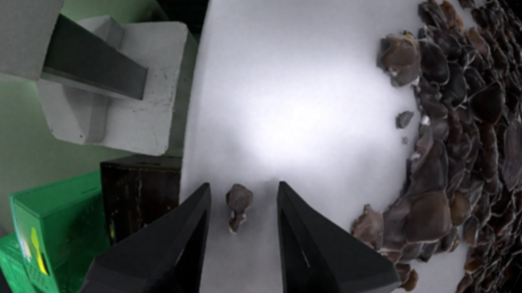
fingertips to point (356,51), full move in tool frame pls 0.075 m right / 0.074 m up / 0.051 m forward
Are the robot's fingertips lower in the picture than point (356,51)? Yes
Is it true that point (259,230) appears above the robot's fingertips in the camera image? No
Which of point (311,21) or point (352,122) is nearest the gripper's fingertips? Point (352,122)
